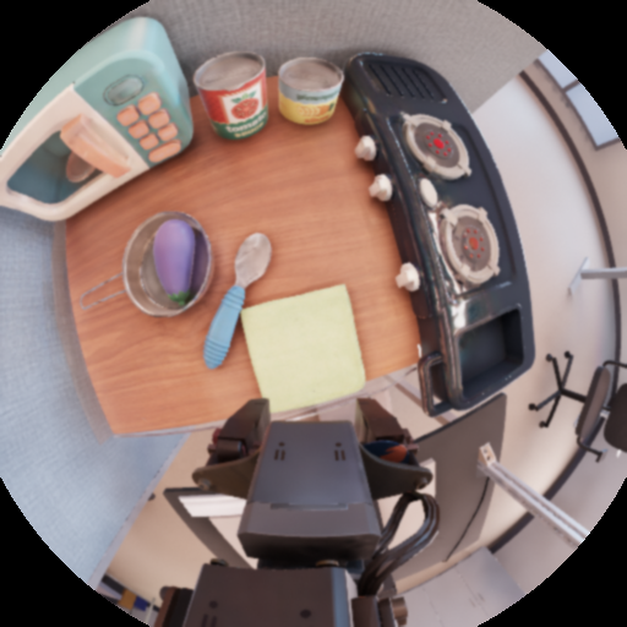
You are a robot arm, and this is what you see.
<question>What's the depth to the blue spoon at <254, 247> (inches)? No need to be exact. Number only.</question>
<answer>9</answer>
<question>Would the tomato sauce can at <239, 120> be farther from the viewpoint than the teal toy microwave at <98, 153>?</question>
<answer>Yes.</answer>
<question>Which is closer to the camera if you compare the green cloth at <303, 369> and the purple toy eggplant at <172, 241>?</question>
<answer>purple toy eggplant</answer>
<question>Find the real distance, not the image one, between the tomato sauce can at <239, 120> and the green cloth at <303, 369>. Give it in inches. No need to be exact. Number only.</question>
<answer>10</answer>
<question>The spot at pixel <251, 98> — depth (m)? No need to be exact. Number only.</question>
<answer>0.15</answer>
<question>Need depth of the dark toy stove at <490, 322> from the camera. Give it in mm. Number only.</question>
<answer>240</answer>
